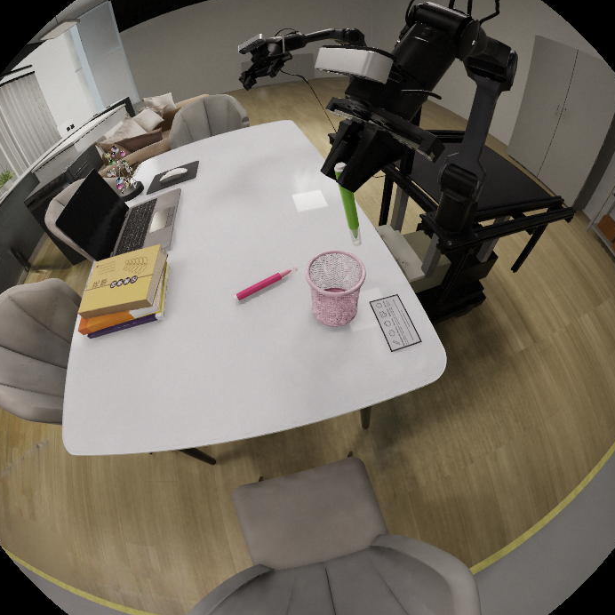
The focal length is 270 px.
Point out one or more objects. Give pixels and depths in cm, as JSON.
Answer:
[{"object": "green marker pen", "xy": [348, 207], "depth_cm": 29.2}, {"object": "pink pen holder", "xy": [338, 293], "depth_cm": 35.6}, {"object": "yellow thick book", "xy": [139, 287], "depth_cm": 44.6}]

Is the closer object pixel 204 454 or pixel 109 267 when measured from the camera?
pixel 109 267

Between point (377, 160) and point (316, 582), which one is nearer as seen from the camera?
point (377, 160)

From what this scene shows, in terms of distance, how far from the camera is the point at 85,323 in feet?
1.456

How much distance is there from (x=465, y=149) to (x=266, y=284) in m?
0.488

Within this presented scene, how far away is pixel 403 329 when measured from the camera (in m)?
0.426

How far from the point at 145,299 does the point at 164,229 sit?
27.6 cm

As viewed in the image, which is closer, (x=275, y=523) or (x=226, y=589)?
(x=226, y=589)

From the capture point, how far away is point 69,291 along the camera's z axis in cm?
61.8

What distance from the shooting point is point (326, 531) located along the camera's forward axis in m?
0.465

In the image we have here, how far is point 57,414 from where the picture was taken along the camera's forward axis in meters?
0.421

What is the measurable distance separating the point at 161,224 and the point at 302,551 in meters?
0.904

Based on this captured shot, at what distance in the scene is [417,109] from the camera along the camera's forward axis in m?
0.198

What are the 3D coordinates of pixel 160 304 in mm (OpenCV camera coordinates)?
(-293, -7, 478)

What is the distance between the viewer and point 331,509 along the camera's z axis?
0.495 metres

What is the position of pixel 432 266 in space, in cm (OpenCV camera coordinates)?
(48.4, -16.1, 95.2)

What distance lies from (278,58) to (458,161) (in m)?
0.498

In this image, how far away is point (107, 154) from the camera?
2.008 ft
